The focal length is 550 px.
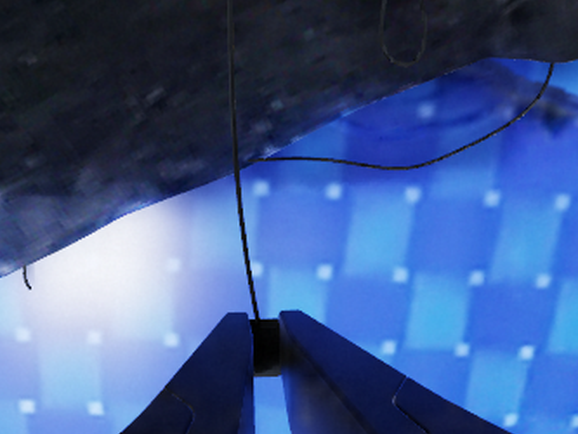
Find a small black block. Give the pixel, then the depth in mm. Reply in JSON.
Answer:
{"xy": [269, 346], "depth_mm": 104}

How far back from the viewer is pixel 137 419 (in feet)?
0.204

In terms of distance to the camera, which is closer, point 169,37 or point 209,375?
point 209,375

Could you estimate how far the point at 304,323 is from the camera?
9.6 centimetres

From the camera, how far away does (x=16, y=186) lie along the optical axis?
0.131 meters

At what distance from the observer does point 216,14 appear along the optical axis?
0.421ft

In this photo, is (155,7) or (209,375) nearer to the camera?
(209,375)

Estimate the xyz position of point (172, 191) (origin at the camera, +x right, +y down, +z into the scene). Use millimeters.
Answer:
(-31, -7, 143)

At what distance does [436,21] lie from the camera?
13.7cm

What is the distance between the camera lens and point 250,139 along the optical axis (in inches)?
5.64

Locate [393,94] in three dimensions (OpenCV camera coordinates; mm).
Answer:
(27, -32, 145)

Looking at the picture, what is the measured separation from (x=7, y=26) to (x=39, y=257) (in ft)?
0.200

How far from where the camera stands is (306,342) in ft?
0.285

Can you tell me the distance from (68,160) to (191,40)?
43 mm

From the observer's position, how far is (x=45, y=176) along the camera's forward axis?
0.132 meters

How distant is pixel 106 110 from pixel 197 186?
0.102ft

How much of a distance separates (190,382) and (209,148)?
0.263 feet

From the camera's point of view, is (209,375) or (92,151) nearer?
(209,375)
